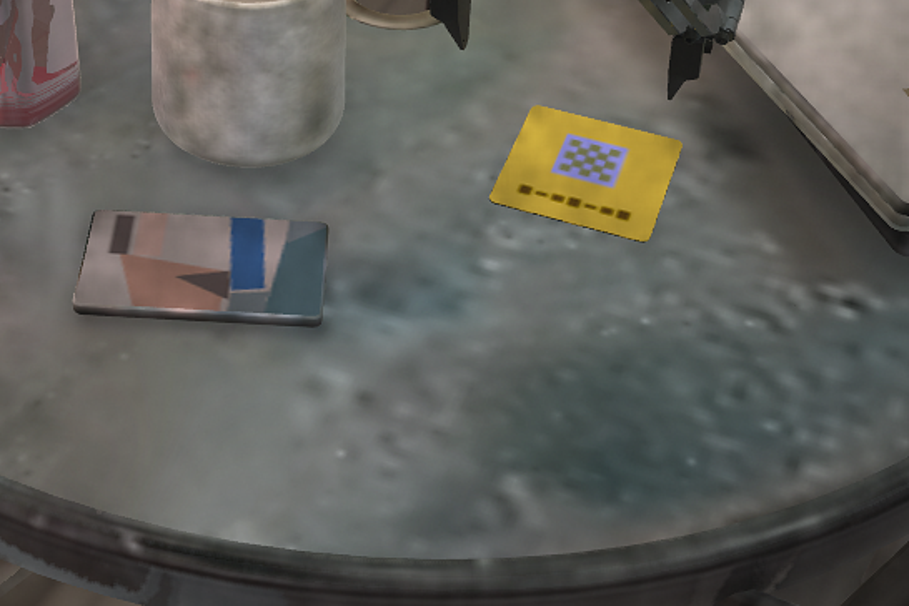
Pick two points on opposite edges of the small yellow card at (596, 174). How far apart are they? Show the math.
True size ~ 7.8 cm
Edge pixels: (509, 151), (665, 192)
Apparent size = sqrt((665 - 509)**2 + (192 - 151)**2) = 161 px
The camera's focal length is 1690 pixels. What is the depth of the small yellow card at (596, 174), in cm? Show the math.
Depth = focal length * true size / apparent size = 1690 * 7.8 / 161 = 81.9 cm
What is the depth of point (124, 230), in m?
0.763
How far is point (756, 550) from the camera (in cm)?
65.7
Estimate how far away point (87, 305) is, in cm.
72.7
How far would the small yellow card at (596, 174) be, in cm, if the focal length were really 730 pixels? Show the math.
Depth = focal length * true size / apparent size = 730 * 7.8 / 161 = 35.4 cm
